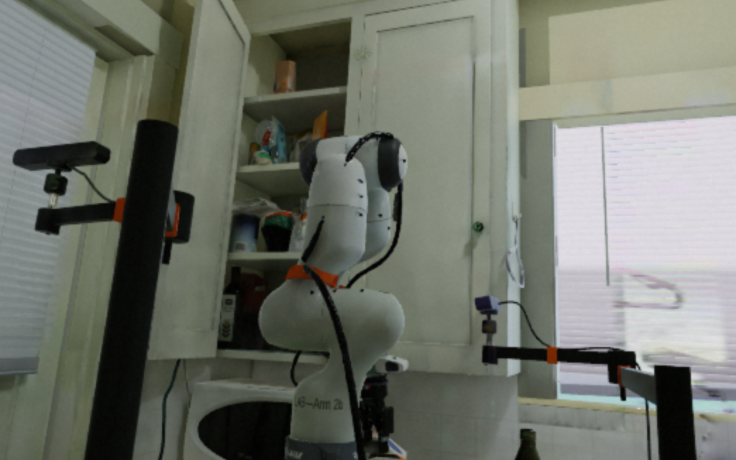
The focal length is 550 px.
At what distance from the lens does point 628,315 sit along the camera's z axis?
63.48 inches

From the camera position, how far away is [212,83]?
1596mm

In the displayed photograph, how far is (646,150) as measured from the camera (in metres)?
1.691

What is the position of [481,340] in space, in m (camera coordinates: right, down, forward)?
(0.291, 0.283, 1.416)

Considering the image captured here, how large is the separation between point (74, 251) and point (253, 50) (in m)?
0.984

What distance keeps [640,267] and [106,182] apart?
1526 mm

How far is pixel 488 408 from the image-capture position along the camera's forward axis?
5.511 feet

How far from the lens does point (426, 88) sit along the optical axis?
1625mm

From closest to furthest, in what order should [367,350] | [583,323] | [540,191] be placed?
[367,350]
[583,323]
[540,191]

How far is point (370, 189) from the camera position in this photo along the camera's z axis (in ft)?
3.686

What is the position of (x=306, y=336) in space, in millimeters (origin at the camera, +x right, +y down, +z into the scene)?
(-102, 177, 928)

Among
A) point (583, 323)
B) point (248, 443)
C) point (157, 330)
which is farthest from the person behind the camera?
point (583, 323)

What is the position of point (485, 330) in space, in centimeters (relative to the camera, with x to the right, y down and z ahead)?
(26.7, 22.8, 124.8)

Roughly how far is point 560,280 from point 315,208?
1.020 metres

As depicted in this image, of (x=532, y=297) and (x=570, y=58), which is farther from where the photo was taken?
(x=570, y=58)

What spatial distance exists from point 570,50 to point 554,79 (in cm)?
11.5

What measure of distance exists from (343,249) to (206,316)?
2.729 feet

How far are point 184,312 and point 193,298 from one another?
0.223ft

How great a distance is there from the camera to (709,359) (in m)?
1.518

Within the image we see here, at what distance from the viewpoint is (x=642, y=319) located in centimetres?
160.0

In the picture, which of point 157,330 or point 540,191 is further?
point 540,191

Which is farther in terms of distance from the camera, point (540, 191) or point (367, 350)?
point (540, 191)

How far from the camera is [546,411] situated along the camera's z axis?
1.627 metres
